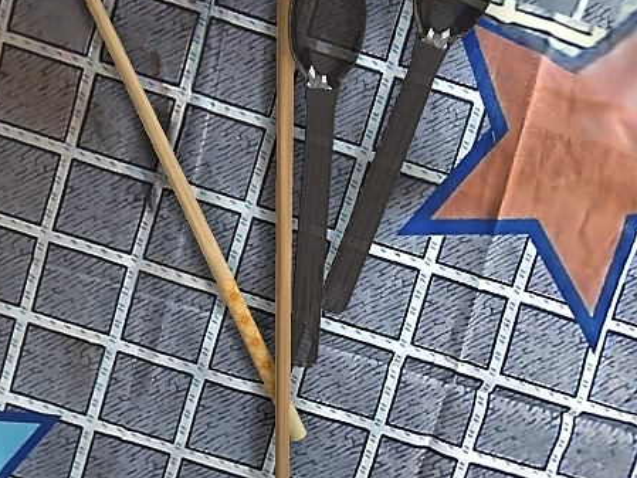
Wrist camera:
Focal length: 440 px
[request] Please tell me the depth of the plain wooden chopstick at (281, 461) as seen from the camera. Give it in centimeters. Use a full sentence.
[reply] The estimated depth of the plain wooden chopstick at (281, 461) from the camera is 19.1 centimeters.
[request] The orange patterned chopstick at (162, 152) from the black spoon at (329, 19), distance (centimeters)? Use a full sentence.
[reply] The actual distance between the orange patterned chopstick at (162, 152) and the black spoon at (329, 19) is close to 9.7 centimeters.
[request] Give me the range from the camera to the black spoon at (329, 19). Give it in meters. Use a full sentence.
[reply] The black spoon at (329, 19) is at a depth of 0.212 meters.
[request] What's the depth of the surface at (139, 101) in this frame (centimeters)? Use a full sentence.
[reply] Measured from the camera, the surface at (139, 101) is 19.8 centimeters away.
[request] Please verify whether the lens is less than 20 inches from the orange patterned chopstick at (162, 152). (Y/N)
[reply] Y
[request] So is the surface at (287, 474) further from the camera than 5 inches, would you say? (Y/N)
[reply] Y
